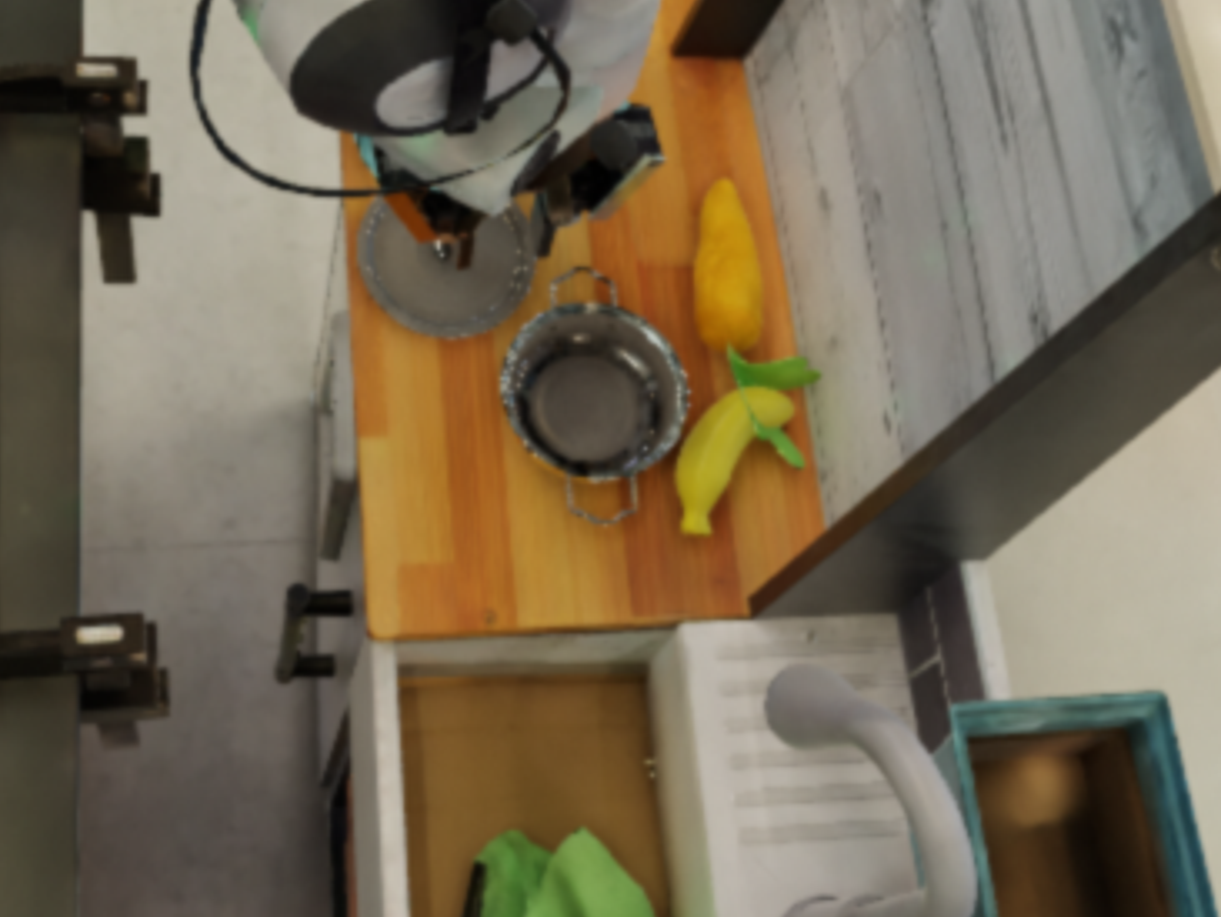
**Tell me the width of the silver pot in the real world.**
The silver pot measures 9.9cm across.

